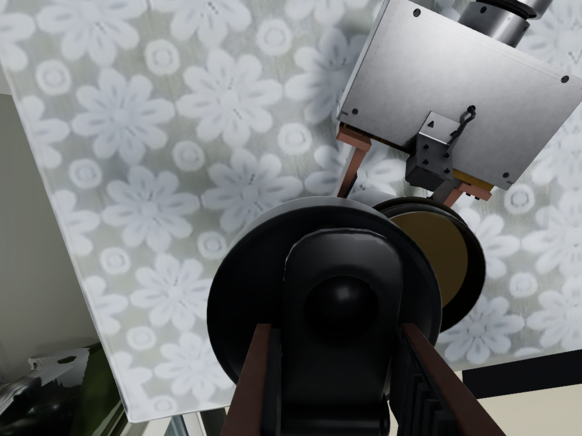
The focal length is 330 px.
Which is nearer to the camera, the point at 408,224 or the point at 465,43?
the point at 465,43

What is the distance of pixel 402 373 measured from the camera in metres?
0.091

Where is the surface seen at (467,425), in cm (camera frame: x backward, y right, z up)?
(-6.3, 3.4, -4.0)

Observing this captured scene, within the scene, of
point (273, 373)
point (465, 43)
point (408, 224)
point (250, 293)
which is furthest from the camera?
point (408, 224)

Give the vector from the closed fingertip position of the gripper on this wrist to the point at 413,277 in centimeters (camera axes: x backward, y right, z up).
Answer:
(-1.4, 3.0, 2.4)

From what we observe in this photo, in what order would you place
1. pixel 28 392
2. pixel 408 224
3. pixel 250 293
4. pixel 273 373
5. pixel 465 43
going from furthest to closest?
pixel 28 392 > pixel 408 224 > pixel 465 43 > pixel 250 293 > pixel 273 373

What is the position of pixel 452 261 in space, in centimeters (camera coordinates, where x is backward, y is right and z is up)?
(-22.4, 11.1, -3.0)

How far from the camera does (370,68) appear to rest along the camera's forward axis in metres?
0.222

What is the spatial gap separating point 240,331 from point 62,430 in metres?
0.974

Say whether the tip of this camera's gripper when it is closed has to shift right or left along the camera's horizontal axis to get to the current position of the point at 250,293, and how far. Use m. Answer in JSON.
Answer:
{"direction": "left", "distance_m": 0.027}

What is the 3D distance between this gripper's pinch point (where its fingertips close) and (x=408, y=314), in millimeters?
32

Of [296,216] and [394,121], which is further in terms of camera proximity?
[394,121]

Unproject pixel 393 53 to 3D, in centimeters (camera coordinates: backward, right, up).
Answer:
(-21.6, 6.7, 10.9)

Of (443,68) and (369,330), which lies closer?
(369,330)

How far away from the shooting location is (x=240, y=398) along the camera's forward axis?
7.0cm

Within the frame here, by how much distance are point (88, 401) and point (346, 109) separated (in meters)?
1.022

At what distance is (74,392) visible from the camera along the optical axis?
0.819m

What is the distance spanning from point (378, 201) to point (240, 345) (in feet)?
0.478

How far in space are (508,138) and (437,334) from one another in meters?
0.178

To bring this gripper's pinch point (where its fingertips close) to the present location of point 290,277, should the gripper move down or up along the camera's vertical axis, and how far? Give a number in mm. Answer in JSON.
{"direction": "up", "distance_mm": 30}

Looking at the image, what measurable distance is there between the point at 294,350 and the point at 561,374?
1.315 m

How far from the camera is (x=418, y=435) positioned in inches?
2.98

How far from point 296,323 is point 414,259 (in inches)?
2.11

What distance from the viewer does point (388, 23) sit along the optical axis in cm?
20.8

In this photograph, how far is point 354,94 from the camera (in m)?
0.232

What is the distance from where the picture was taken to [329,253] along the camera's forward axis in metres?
0.081

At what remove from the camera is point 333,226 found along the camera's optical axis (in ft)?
0.360
